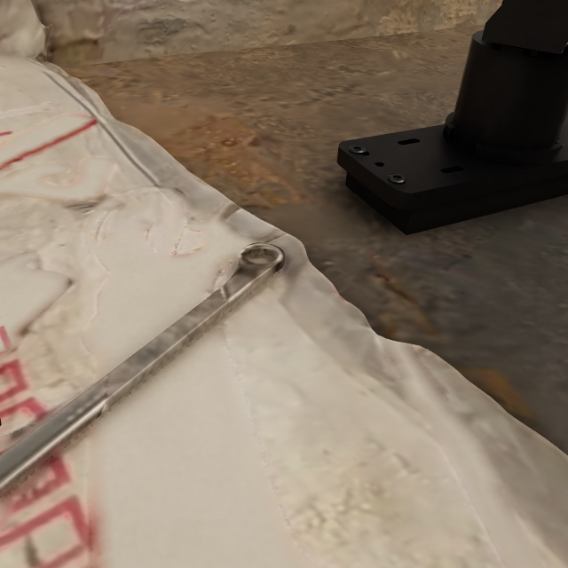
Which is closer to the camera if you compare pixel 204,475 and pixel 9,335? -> pixel 204,475
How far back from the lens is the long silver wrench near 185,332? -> roughly 22.1 cm
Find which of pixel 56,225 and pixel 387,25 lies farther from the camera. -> pixel 387,25
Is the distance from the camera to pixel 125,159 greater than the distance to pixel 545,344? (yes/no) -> yes
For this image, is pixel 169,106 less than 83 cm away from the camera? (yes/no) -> yes
